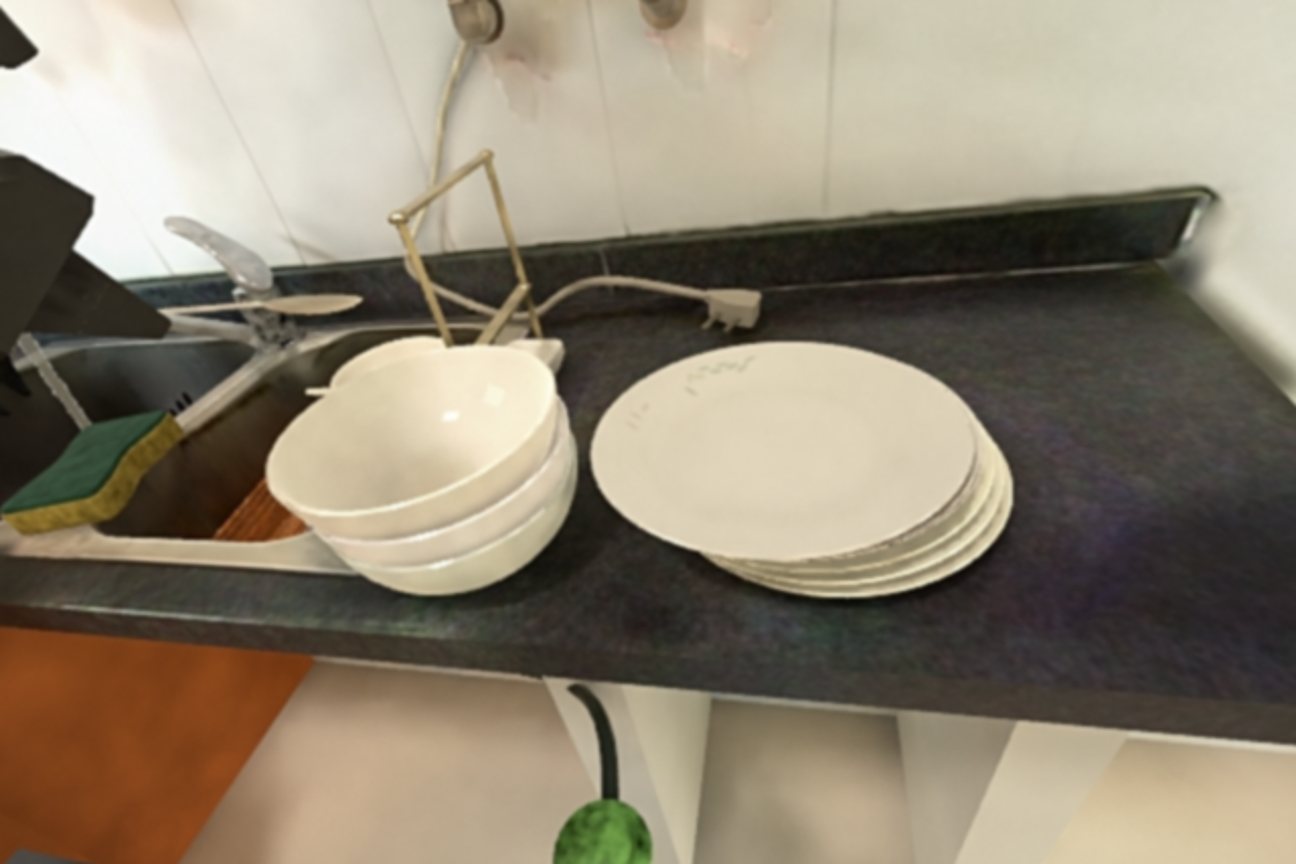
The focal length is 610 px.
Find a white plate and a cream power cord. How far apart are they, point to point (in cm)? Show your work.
White plate: at (742, 425), depth ≈ 36.0 cm
Cream power cord: at (730, 306), depth ≈ 53.4 cm
Gap across the image ≈ 11.8 cm
Depth gap = 53.4 - 36.0 = 17.4 cm
Straight-line distance = sqrt(gap across the image^2 + depth gap^2) = sqrt(11.8^2 + 17.4^2) = 21.0 cm
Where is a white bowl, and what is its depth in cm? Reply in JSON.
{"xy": [454, 539], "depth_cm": 29.0}
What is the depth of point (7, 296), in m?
0.182
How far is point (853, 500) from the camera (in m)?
0.291
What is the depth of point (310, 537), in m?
0.421
